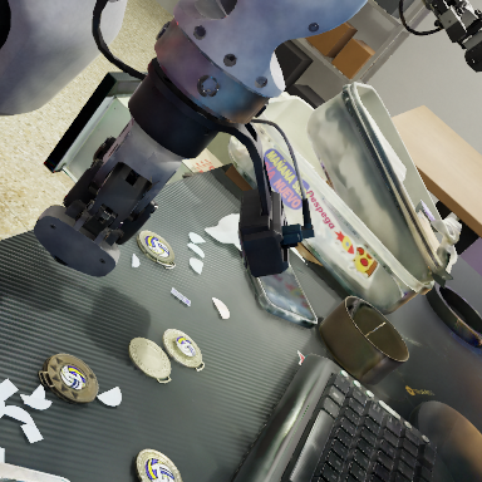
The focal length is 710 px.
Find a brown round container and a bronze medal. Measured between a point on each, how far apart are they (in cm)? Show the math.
Brown round container: pixel (349, 340), depth: about 69.5 cm
Bronze medal: pixel (59, 374), depth: about 44.0 cm
Difference across the image: about 24.7 cm
Depth difference = 69.5 - 44.0 = 25.5 cm
Distance = sqrt(difference across the image^2 + depth difference^2) = sqrt(24.7^2 + 25.5^2) = 35.5 cm
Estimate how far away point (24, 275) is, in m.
0.498
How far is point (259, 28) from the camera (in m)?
0.371
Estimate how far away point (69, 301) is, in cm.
50.8
